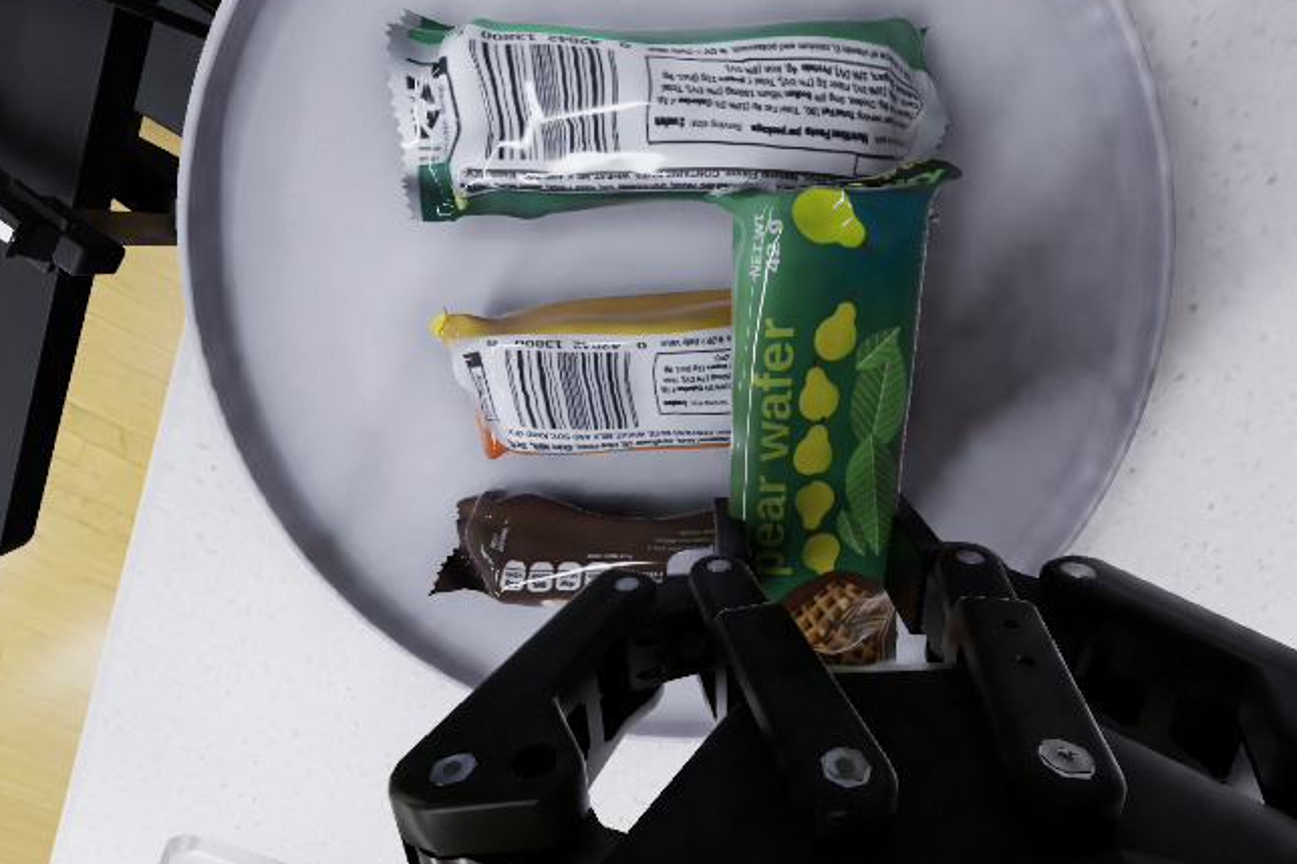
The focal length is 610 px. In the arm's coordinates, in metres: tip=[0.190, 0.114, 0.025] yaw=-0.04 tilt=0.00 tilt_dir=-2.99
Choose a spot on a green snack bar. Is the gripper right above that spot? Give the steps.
Green snack bar: at (500, 139)
Going straight down, the gripper lands at: (789, 485)
Offset right in the image ≈ -0.071 m
Offset up in the image ≈ 0.097 m
Image right, in the arm's axes = (cos(yaw), sin(yaw)) = (cos(-0.04), sin(-0.04)) = (0.999, -0.040)
Image up, in the arm's axes = (-sin(yaw), cos(yaw)) = (0.040, 0.999)
Move = offset right × image right + offset up × image up = -0.071 × (0.999, -0.040) + 0.097 × (0.040, 0.999) = (-0.067, 0.100) m
Goal = tip + move = (0.190, 0.114) + (-0.067, 0.100) = (0.123, 0.214) m
Distance to move = √((-0.067)² + 0.100²) = 0.120 m
Lined up (within 0.02 m)? 0.120 ≥ 0.02, so no
